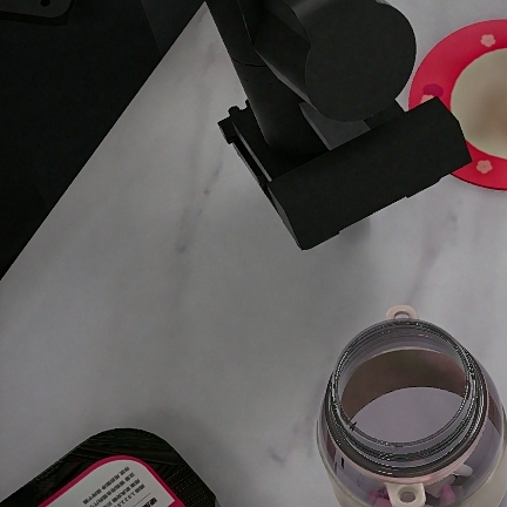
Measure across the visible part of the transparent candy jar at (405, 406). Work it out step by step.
Real size ≈ 8.0 cm
Opposite edges: (320, 406), (503, 406)
Size in the image = 503 - 320 = 183 px
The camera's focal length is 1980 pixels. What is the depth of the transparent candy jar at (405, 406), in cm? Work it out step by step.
Distance from the camera = focal length * real size / size in the image = 1980 * 8.0 / 183 = 86.6 cm
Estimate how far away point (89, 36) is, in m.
1.25
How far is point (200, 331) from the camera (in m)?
1.08
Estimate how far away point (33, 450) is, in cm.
105.3
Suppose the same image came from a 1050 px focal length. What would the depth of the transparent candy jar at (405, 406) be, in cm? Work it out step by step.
Distance from the camera = focal length * real size / size in the image = 1050 * 8.0 / 183 = 45.9 cm
